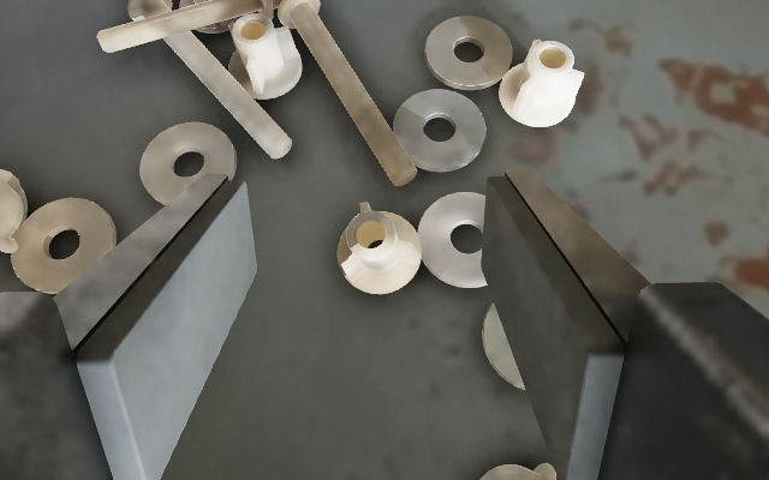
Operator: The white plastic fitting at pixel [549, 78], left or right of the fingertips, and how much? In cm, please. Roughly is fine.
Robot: 5 cm right, roughly.
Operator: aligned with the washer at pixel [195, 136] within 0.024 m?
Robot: No
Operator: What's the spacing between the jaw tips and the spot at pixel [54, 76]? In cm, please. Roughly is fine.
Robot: Looks like 14 cm.
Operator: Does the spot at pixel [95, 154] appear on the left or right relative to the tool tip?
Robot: Confirmed: left.
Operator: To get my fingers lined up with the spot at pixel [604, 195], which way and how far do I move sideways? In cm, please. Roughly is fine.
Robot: My estimate is 7 cm right.
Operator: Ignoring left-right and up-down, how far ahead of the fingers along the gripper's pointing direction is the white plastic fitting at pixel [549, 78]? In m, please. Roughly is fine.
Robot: 0.07 m from the fingertips.
